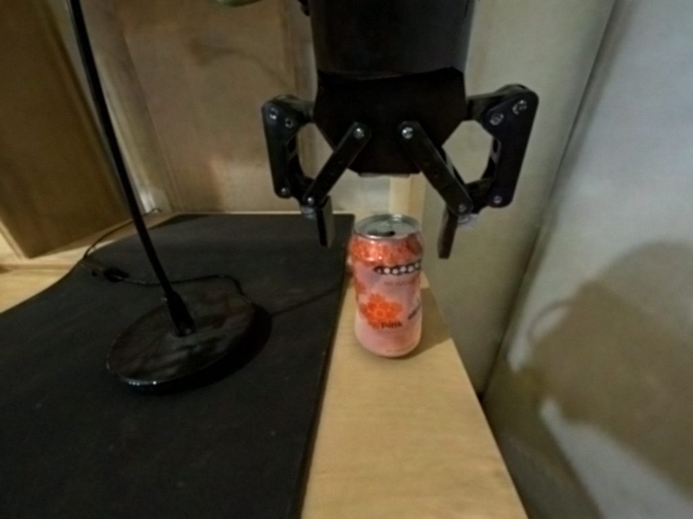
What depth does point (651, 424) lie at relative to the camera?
0.375m

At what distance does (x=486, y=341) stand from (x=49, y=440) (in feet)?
2.881

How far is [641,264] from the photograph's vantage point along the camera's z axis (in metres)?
0.389

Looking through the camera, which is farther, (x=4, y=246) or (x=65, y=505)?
(x=4, y=246)

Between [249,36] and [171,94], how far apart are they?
0.190 metres

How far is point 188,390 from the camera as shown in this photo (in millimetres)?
209

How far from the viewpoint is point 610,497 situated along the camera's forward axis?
43.5 cm

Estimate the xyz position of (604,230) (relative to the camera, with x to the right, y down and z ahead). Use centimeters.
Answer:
(44.7, -5.0, 44.7)

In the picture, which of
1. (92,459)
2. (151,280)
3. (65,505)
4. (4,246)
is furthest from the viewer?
(4,246)

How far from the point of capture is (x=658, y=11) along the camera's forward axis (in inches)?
14.46

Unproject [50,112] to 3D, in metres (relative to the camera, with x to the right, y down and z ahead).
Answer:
(-0.492, -0.244, 0.429)

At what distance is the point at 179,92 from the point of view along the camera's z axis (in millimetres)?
500

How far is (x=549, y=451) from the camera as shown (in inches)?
22.67

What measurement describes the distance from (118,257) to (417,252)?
0.450m

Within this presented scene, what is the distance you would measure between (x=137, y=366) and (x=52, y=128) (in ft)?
1.634

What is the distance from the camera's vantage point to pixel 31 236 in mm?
406

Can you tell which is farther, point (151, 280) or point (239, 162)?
point (239, 162)
